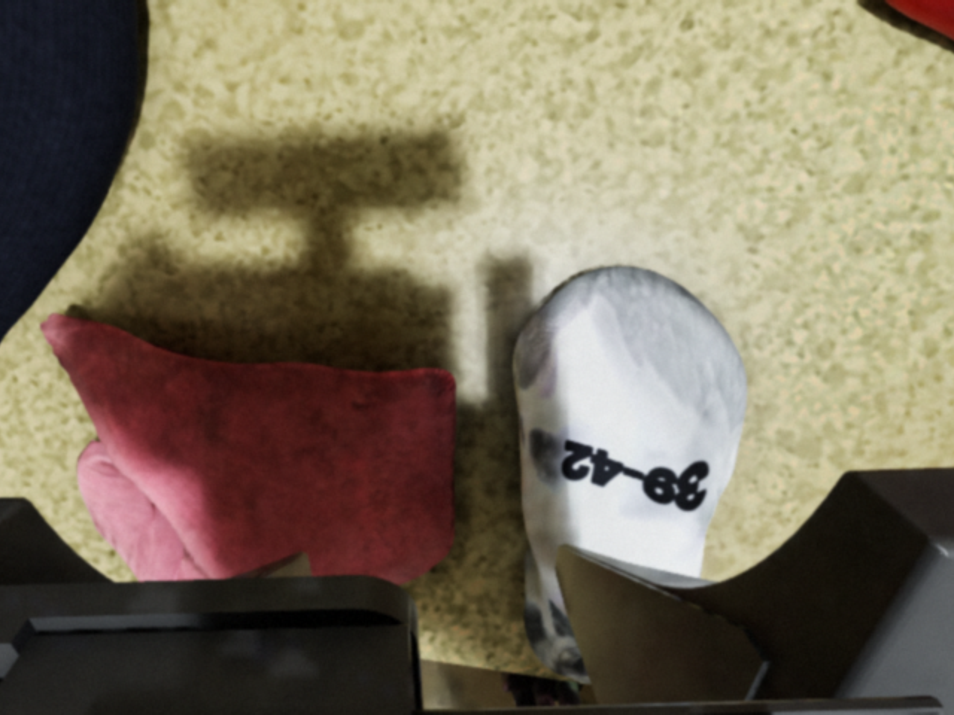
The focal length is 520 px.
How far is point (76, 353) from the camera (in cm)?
19.2
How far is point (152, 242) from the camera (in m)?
0.210
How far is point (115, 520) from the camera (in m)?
0.222
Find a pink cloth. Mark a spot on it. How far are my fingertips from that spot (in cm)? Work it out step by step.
Where the fingertips would meet: pixel (432, 560), depth ~ 15.8 cm
Pink cloth: pixel (272, 429), depth ~ 18.3 cm
Ahead = object depth - fingertip depth = 18.3 - 15.8 = 2.5 cm
Right of the fingertips ~ -5.5 cm
Down from the fingertips ~ -3.6 cm
Straight-line distance = sqrt(ahead**2 + right**2 + down**2) = sqrt(2.5**2 + (-5.5)**2 + (-3.6)**2) = 7.0 cm
